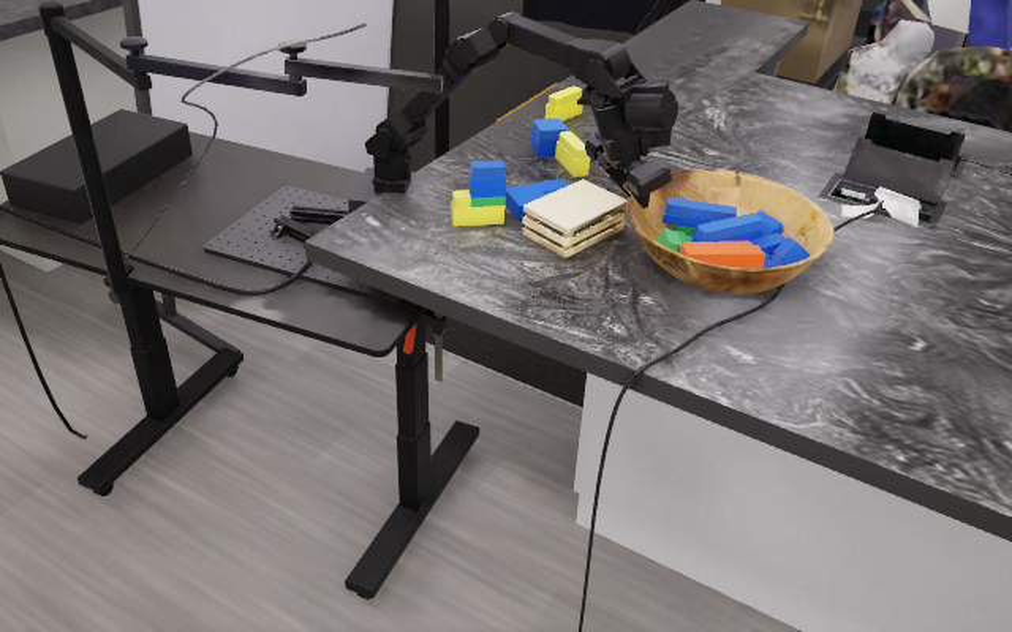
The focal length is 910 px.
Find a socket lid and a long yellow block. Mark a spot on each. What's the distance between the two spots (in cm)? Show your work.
Socket lid: pixel (889, 173), depth ≈ 186.9 cm
Long yellow block: pixel (571, 155), depth ≈ 185.4 cm
Difference in the image plane ≈ 65.4 cm
Depth difference = 186.9 - 185.4 = 1.5 cm
Distance = √(difference in the image plane² + depth difference²) = √(65.4² + 1.5²) = 65.4 cm
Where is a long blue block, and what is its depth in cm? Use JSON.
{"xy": [688, 218], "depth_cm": 162.7}
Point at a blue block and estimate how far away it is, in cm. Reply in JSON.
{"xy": [547, 147], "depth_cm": 192.1}
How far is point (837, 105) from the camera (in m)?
2.229
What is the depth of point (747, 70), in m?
2.399
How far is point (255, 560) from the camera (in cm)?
224.8
